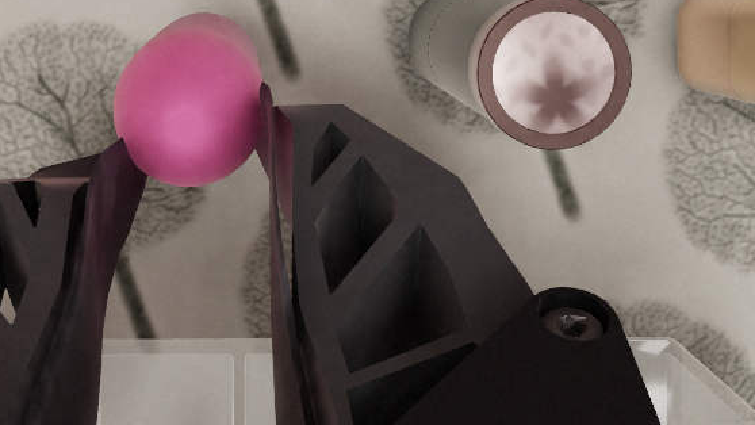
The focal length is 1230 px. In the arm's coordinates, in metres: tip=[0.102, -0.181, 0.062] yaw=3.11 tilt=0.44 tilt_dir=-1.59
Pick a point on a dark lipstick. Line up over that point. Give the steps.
Dark lipstick: at (422, 19)
Where the gripper would land: (194, 87)
Gap right in the image ≈ 0.040 m
Gap up in the image ≈ 0.006 m
Image right, in the arm's axes = (cos(yaw), sin(yaw)) = (cos(3.11), sin(3.11)) = (-1.000, 0.032)
Image up, in the arm's axes = (-sin(yaw), cos(yaw)) = (-0.032, -1.000)
Move = gap right * image right + gap up * image up = 0.040 * (-1.000, 0.032) + 0.006 * (-0.032, -1.000) = (-0.040, -0.005) m
Goal = tip + move = (0.102, -0.181) + (-0.040, -0.005) = (0.062, -0.186) m
Length of the move = sqrt((-0.040)^2 + (-0.005)^2) = 0.040 m
Lined up to begin with (within 0.02 m)? 0.040 >= 0.02, so no
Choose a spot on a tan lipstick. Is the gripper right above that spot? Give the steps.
Tan lipstick: at (704, 60)
Where the gripper would land: (194, 87)
Gap right in the image ≈ 0.091 m
Gap up in the image ≈ -0.001 m
Image right, in the arm's axes = (cos(yaw), sin(yaw)) = (cos(3.11), sin(3.11)) = (-1.000, 0.032)
Image up, in the arm's axes = (-sin(yaw), cos(yaw)) = (-0.032, -1.000)
Move = gap right * image right + gap up * image up = 0.091 * (-1.000, 0.032) + (-0.001) * (-0.032, -1.000) = (-0.091, 0.004) m
Goal = tip + move = (0.102, -0.181) + (-0.091, 0.004) = (0.011, -0.177) m
Length of the move = sqrt((-0.091)^2 + 0.004^2) = 0.091 m
Lined up (within 0.02 m)? 0.091 >= 0.02, so no
